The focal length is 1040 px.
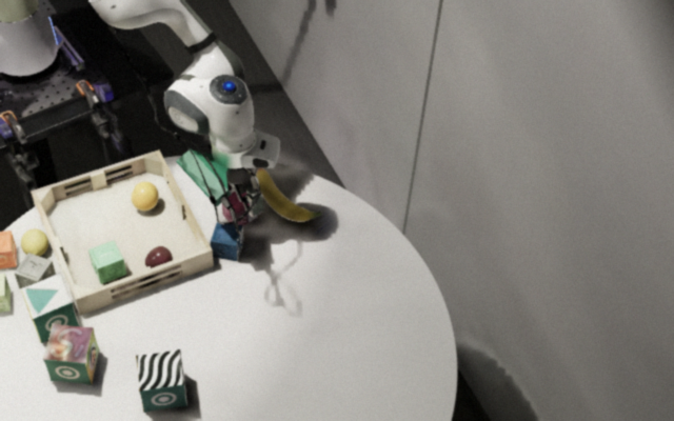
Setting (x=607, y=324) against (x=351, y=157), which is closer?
(x=607, y=324)

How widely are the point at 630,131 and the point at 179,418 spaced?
3.094ft

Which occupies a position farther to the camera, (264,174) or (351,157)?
(351,157)

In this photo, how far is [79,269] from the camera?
2.08m

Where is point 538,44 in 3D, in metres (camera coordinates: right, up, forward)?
(0.378, 0.311, 1.954)

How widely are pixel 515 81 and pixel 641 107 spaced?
1.280ft

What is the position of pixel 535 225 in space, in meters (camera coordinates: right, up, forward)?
(0.415, -0.032, 2.182)

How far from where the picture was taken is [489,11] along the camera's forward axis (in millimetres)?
2083

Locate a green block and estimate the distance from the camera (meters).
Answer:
(103, 256), 2.041 meters

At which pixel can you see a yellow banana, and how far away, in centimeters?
(275, 198), 217.8 centimeters

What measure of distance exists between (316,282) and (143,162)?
0.46 metres

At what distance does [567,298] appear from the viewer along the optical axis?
7.069 feet

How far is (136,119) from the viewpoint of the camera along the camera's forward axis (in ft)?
11.05

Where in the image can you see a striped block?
(172,393)

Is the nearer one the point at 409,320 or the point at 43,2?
the point at 409,320

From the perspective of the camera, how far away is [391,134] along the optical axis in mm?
2748

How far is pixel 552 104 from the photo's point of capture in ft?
6.48

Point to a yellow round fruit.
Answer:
(139, 200)

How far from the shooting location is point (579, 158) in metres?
1.95

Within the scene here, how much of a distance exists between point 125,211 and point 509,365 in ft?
3.26

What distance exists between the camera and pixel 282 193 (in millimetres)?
2236
